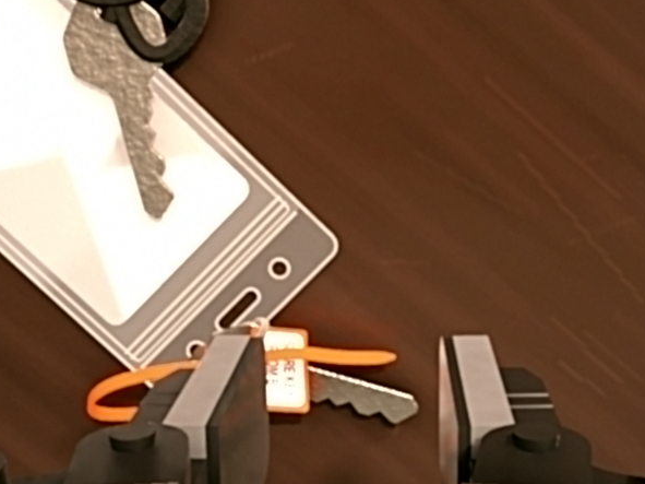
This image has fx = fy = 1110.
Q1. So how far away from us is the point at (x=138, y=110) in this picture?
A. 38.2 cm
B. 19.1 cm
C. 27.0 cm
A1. C

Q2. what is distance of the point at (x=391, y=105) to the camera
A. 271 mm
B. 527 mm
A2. A

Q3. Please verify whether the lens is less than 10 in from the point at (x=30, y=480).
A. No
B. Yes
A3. B

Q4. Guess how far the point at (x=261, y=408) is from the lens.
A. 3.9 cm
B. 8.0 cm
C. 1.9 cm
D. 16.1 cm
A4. D

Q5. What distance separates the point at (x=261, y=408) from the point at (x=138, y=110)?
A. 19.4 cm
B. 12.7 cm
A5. B

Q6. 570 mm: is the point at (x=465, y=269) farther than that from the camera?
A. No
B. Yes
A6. A

